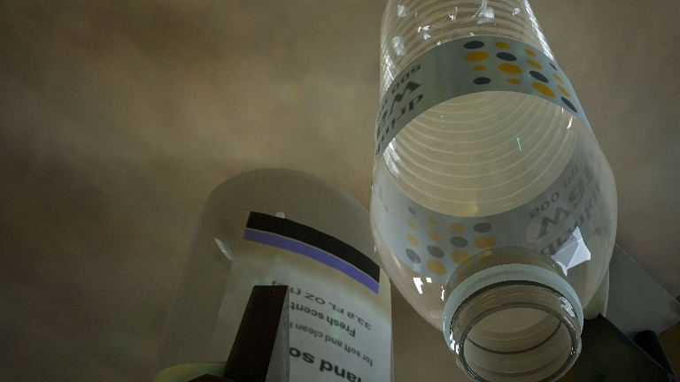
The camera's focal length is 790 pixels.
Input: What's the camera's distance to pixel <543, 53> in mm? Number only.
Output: 223
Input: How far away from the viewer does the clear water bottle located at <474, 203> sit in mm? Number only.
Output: 168
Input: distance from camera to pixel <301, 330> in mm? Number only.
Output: 266
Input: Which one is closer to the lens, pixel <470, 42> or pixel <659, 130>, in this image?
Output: pixel <470, 42>
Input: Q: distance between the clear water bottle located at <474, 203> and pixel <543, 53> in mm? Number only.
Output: 75
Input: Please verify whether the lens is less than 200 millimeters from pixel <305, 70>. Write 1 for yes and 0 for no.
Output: 0
